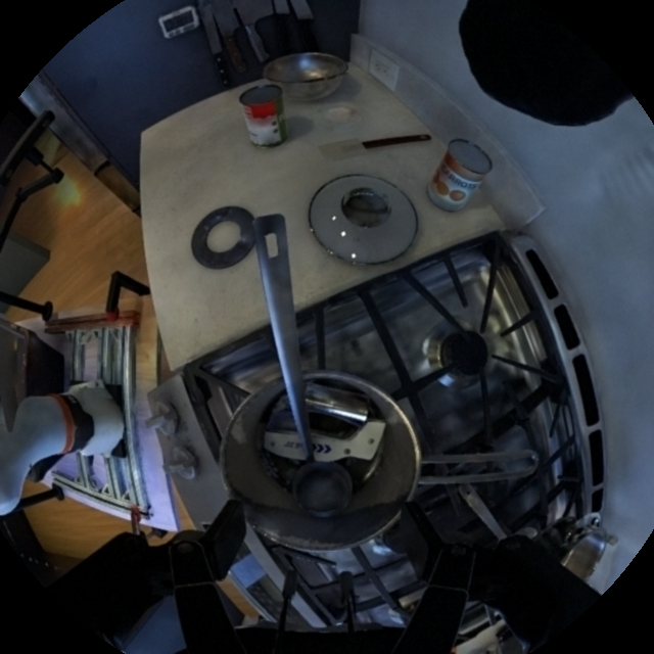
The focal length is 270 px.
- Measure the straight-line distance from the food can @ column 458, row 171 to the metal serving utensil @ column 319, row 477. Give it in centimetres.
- 45.1 centimetres
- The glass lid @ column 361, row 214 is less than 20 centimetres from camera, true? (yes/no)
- No
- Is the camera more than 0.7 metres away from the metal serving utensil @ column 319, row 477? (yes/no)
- No
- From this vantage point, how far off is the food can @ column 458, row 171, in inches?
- 12.1 inches
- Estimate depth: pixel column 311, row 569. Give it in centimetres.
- 30.9 centimetres
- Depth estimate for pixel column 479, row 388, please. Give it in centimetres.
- 37.5 centimetres
